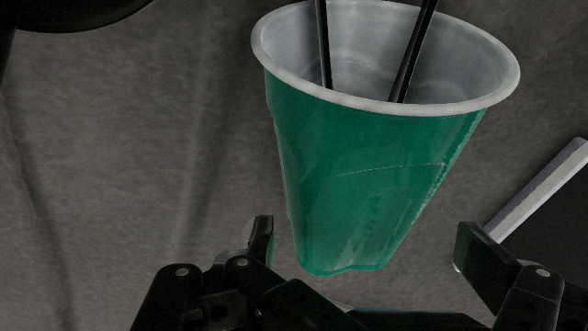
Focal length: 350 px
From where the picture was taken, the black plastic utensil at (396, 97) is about 177 mm away.
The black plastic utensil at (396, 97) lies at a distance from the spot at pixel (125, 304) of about 273 mm.
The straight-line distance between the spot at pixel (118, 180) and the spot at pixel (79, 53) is 81 mm.
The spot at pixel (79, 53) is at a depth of 182 mm.
